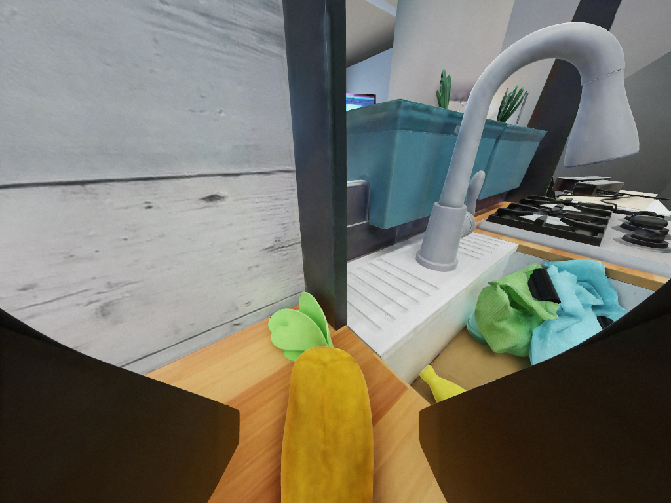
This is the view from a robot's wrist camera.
[INFO] range to the radish at 500,116 (centimeters): 36
[INFO] range to the gray faucet at 597,141 (centimeters): 16
[INFO] range to the yellow toy vegetable at 337,457 (centimeters): 8
[INFO] range to the green cloth at 516,310 (centimeters): 23
[INFO] range to the tap at 472,191 (centimeters): 26
[INFO] range to point 579,121 (centimeters): 17
